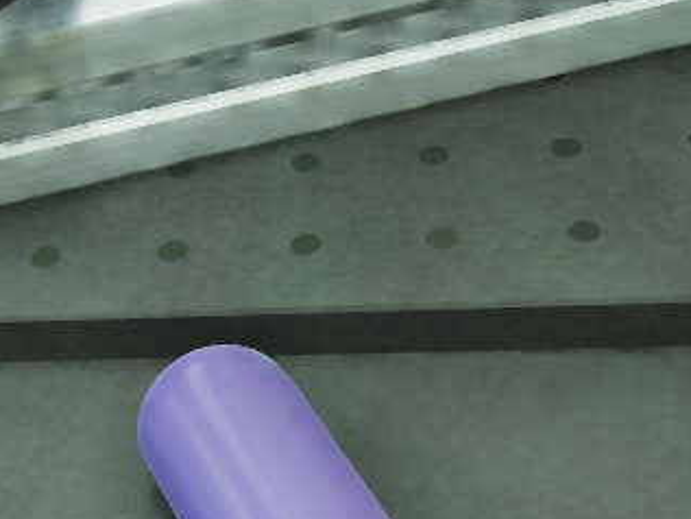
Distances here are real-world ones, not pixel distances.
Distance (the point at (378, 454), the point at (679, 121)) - 9.6cm.
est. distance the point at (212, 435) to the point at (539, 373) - 7.1cm.
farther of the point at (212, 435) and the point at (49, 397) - The point at (49, 397).
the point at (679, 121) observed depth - 30.7cm.
